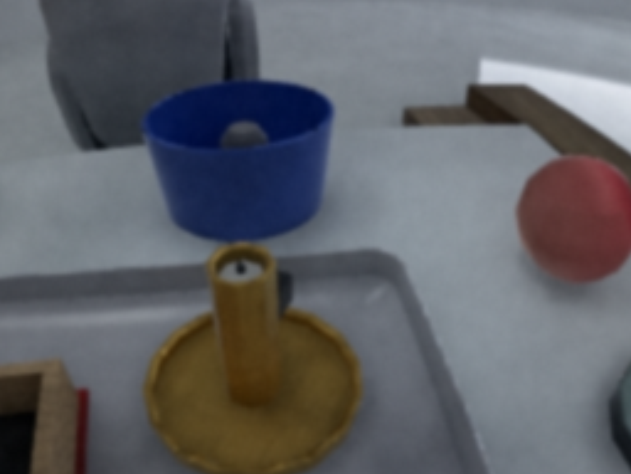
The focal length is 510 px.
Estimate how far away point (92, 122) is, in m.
0.51
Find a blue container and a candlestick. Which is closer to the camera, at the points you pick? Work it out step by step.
Blue container: pixel (203, 206), depth: about 30.1 cm
Candlestick: pixel (257, 361), depth: about 19.1 cm
Comparison: 19.1 < 30.1
Closer: candlestick
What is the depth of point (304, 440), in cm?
19.2
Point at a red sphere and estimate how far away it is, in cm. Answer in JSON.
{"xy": [597, 228], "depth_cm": 22.1}
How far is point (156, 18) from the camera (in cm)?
42.6
